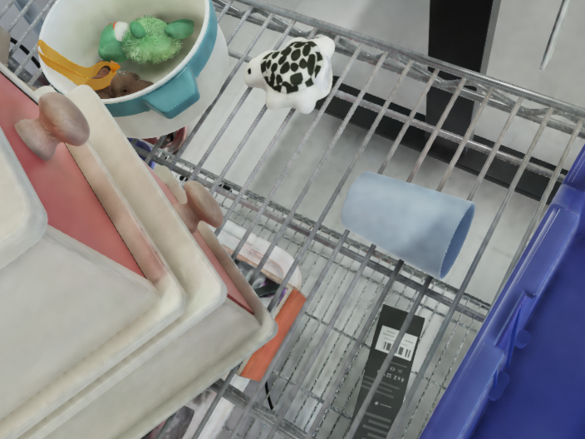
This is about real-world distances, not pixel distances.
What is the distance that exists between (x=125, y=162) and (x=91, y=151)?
1.7 centimetres

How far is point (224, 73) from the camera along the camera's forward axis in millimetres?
405

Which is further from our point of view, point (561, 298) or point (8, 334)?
point (561, 298)

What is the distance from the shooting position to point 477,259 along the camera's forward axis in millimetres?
331

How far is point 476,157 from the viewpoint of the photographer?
1025mm

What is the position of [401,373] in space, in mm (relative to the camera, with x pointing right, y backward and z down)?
(154, -764, 217)

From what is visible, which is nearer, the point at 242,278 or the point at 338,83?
the point at 242,278

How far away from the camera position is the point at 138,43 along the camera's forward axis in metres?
0.409

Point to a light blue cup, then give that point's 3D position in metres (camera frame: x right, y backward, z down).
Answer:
[370,206], at (0.045, -0.315, -0.007)

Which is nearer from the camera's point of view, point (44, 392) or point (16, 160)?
point (16, 160)

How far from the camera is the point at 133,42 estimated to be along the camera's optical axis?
0.409 meters

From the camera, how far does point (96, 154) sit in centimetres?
27.1

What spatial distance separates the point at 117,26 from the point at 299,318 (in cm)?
26.1

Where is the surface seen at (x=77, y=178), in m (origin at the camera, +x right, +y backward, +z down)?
(-0.097, -0.247, -0.019)

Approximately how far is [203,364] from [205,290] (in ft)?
0.318

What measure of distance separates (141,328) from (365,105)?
23.5 cm

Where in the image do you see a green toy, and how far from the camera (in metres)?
[159, 35], 0.411 metres

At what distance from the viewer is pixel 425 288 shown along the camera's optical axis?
0.331m

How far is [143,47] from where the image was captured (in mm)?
409
